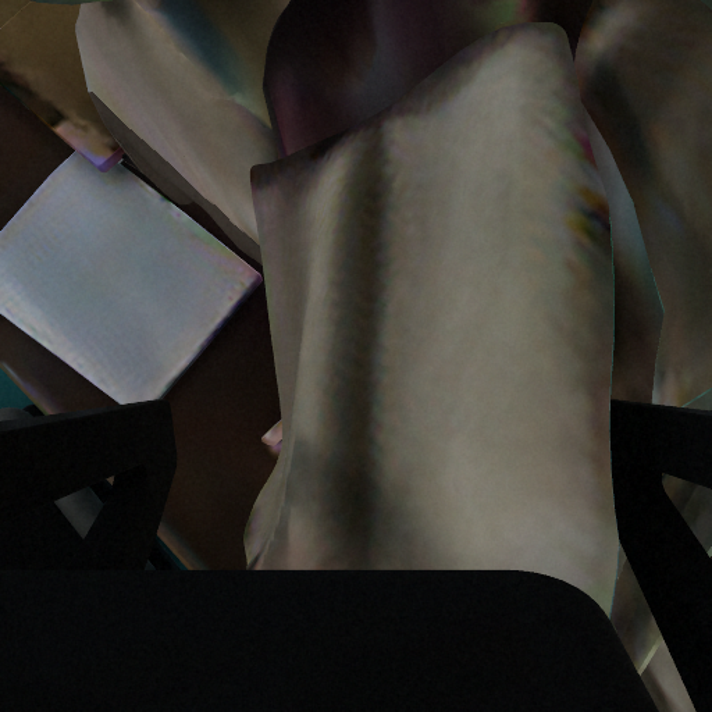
(1) Can you tell if the light grey paper sheet near (106, 259) is more than 20cm away from the camera?
Solution: Yes.
(2) camera distance: the surface at (57, 346) less than the surface at (598, 159)?
Solution: No.
(3) How far does the camera sit from the surface at (598, 434)? (in centimetres)
Solution: 8.0cm.
(4) At what distance from the camera does the surface at (495, 438) appear? (in centimetres)
Solution: 8.2cm.
(5) please estimate depth for the surface at (427, 438)
(in centimetres)
Solution: 8.8cm.
(6) Estimate the distance from the camera to the surface at (505, 248). (in centimetres)
Solution: 8.4cm.
